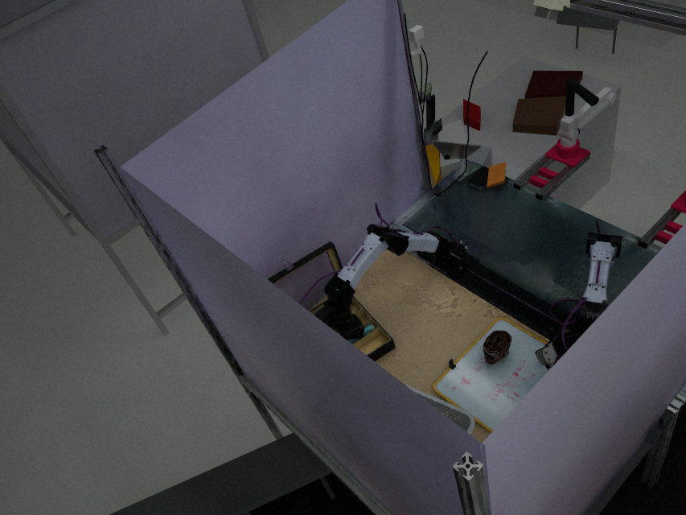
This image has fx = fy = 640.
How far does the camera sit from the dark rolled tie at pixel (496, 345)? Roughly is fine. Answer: 202 cm
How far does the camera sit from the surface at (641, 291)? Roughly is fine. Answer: 109 cm
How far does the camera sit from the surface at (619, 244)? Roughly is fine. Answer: 173 cm
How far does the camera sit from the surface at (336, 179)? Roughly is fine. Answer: 219 cm
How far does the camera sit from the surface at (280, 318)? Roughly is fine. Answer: 132 cm
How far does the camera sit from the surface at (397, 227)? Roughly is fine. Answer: 253 cm
